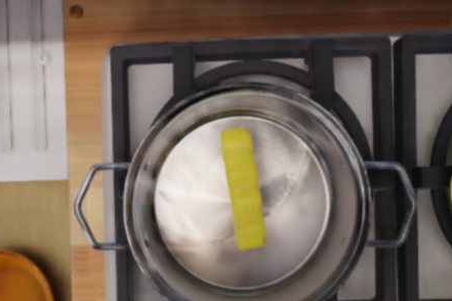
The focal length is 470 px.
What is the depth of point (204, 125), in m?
0.214
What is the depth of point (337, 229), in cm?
20.7
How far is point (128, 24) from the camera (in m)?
0.247
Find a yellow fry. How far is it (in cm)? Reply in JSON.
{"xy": [245, 172], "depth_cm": 20.2}
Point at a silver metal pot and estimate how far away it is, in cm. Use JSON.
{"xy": [284, 121], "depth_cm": 21.3}
